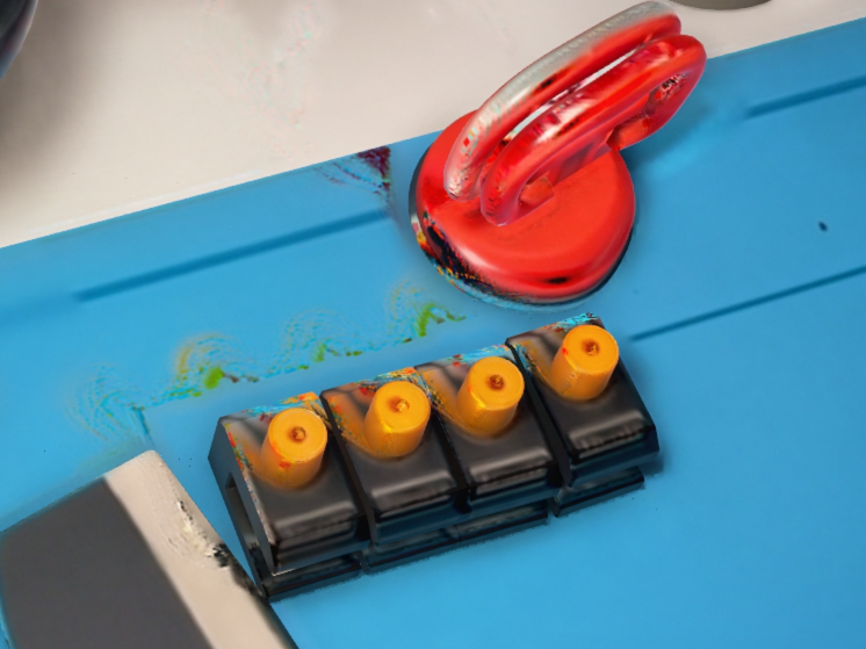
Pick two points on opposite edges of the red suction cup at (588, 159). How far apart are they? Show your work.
Actual span ≈ 7.8 cm
Edges: (439, 272), (702, 74)
Span in the image = √((702 - 439)² + (272 - 74)²) = 329 px
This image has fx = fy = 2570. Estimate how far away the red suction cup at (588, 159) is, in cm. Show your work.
Depth = focal length · actual span / span in the image = 2570 · 7.8 / 329 = 60.9 cm
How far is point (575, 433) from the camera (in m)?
0.57
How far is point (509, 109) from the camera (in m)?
0.56
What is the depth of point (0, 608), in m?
0.56
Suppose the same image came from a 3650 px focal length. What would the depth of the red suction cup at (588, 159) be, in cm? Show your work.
Depth = focal length · actual span / span in the image = 3650 · 7.8 / 329 = 86.5 cm
